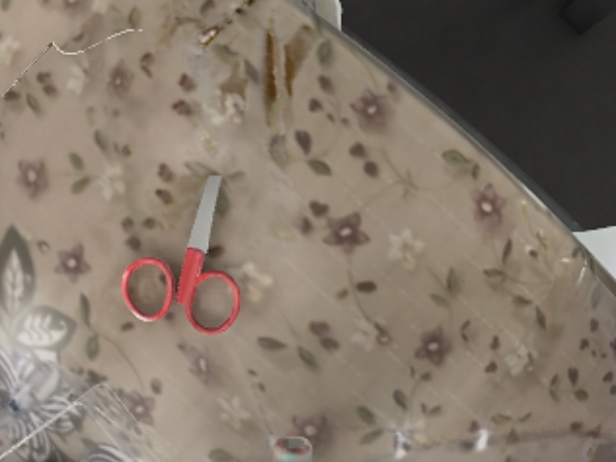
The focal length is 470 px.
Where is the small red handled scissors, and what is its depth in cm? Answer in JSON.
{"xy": [197, 232], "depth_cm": 13.9}
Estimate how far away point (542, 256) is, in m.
0.141
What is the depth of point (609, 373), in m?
0.138
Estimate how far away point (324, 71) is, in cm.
14.5
